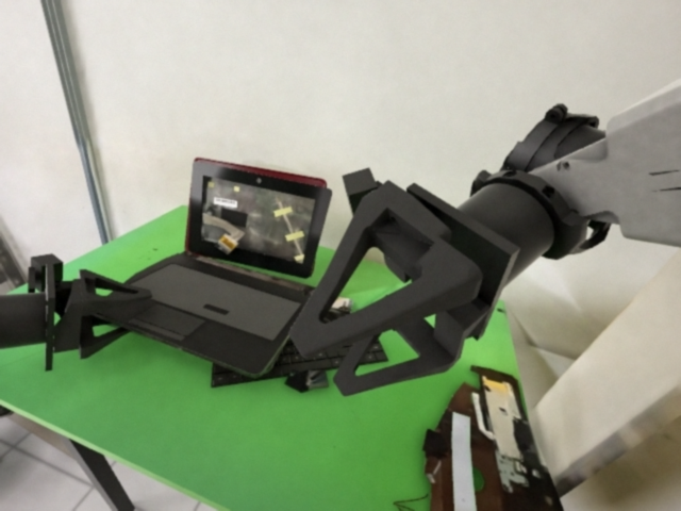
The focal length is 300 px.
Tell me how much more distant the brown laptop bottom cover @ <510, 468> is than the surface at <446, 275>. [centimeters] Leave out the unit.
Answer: 23.4
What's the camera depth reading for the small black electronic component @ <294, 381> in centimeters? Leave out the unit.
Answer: 40.2
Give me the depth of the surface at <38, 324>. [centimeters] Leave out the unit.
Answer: 31.6
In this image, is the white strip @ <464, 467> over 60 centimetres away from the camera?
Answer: No.
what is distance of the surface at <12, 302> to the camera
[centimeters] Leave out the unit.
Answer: 30.9
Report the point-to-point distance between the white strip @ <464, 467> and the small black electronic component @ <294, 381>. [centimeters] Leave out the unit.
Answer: 22.3
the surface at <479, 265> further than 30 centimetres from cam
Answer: No.
